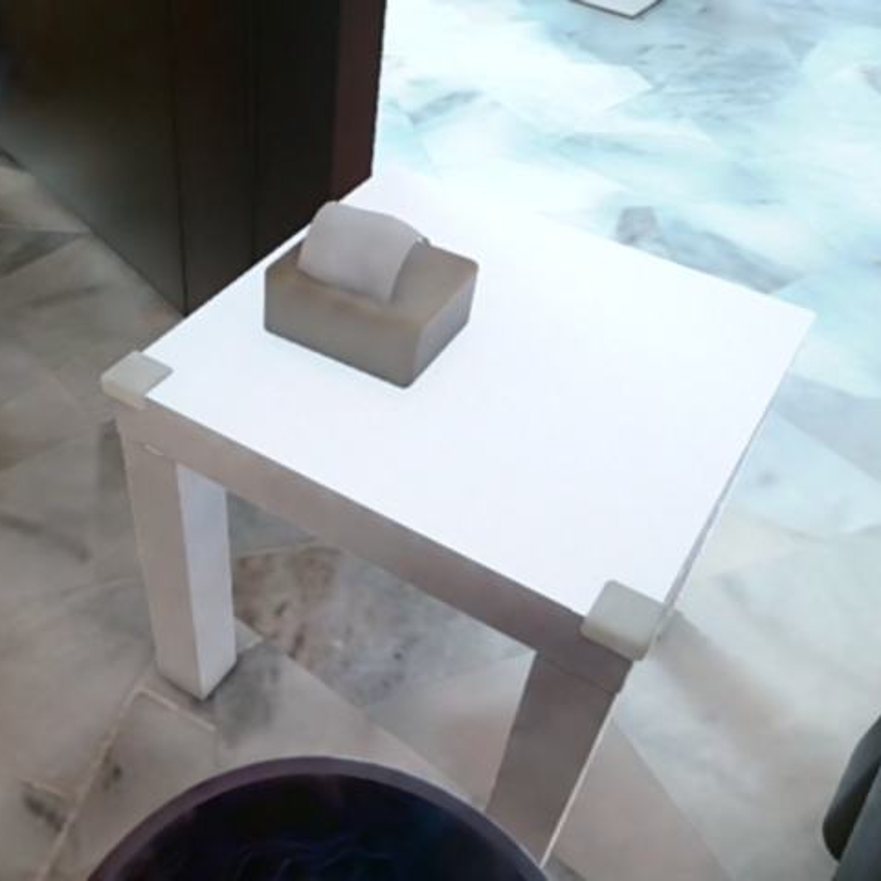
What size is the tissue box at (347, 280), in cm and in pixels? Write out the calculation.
Actual size ≈ 12.5 cm
Endpoints: (283, 254), (462, 329)
Apparent size = √((462 - 283)² + (329 - 254)²) = 194 px
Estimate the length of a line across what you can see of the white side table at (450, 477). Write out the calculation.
Actual size ≈ 34.7 cm
Endpoints: (163, 336), (682, 592)
Apparent size = √((682 - 163)² + (592 - 336)²) = 579 px
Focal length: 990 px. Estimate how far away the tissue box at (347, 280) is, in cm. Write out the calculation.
Distance from the camera = focal length · actual size / apparent size = 990 · 12.5 / 194 = 63.8 cm
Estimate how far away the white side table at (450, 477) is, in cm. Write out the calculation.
Distance from the camera = focal length · actual size / apparent size = 990 · 34.7 / 579 = 59.3 cm
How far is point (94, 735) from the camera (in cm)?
81.6
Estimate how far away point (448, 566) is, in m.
0.538
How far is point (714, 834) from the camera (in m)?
0.774
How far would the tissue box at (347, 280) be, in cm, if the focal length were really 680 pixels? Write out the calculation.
Distance from the camera = focal length · actual size / apparent size = 680 · 12.5 / 194 = 43.8 cm
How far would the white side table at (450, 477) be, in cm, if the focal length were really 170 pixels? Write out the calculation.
Distance from the camera = focal length · actual size / apparent size = 170 · 34.7 / 579 = 10.2 cm
